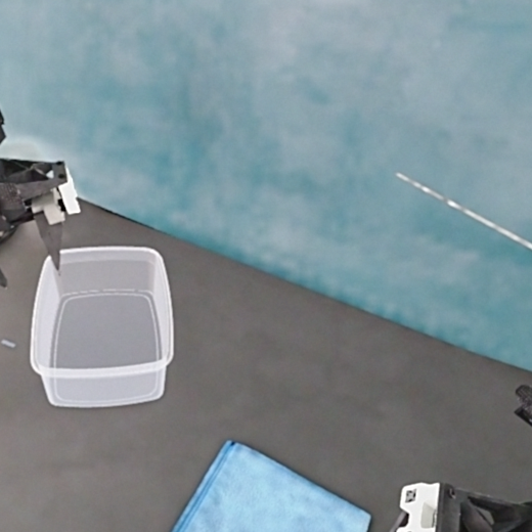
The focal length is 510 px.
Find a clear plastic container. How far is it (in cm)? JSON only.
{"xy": [80, 340], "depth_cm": 64.7}
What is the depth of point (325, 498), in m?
0.506
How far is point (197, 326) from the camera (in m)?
0.677
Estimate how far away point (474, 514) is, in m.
0.319
